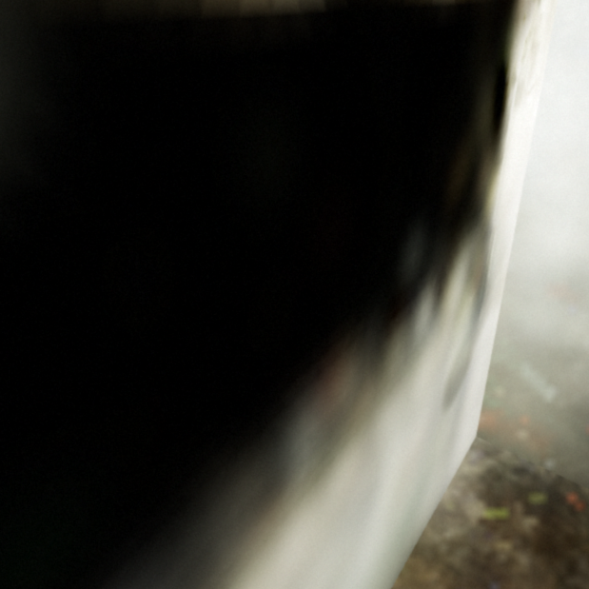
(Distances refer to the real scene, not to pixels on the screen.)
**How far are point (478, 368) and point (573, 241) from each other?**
~0.5 m

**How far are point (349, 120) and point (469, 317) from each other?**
~0.8 m

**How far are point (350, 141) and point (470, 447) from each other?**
~1.5 m

